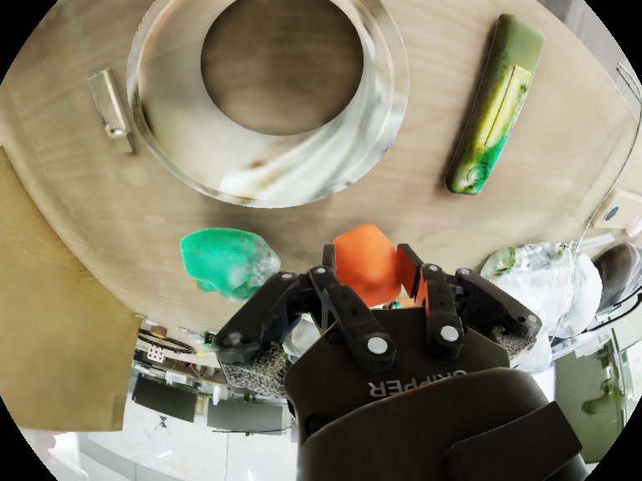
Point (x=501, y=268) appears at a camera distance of 7.4 inches.
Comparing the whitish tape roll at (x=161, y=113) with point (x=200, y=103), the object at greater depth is point (x=200, y=103).
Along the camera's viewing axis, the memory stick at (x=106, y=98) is 3.2 inches out.
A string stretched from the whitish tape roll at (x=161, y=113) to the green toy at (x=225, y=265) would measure 4.1 inches.
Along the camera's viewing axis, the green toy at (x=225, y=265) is 5.9 inches out.
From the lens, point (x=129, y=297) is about 12.8 inches away.
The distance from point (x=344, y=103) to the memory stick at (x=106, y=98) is 5.2 inches.
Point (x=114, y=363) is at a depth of 11.8 inches.
